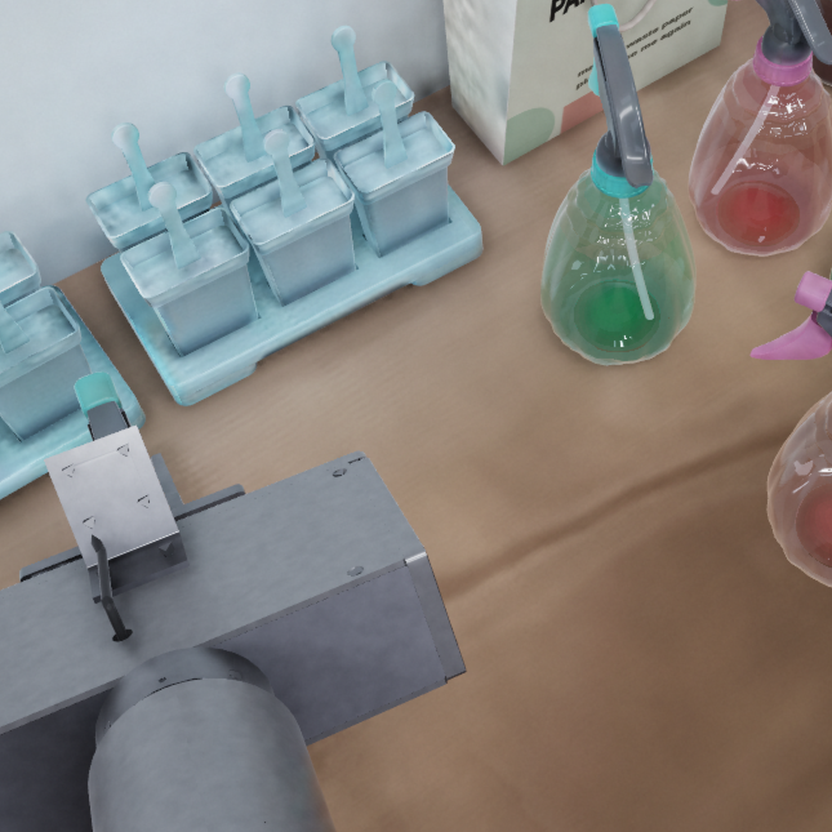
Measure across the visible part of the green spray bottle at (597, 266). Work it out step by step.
Real size ≈ 8.4 cm
Edge pixels: (543, 265), (696, 268)
Size in the image = √((696 − 543)² + (268 − 265)²) = 153 px
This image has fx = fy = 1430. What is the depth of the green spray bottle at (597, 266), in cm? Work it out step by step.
Distance from the camera = focal length × real size ÷ size in the image = 1430 × 8.4 ÷ 153 = 78.5 cm
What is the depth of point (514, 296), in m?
0.84
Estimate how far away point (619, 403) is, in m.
0.81
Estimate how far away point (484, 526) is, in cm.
76.5
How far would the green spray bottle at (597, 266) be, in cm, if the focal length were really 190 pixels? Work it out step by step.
Distance from the camera = focal length × real size ÷ size in the image = 190 × 8.4 ÷ 153 = 10.4 cm
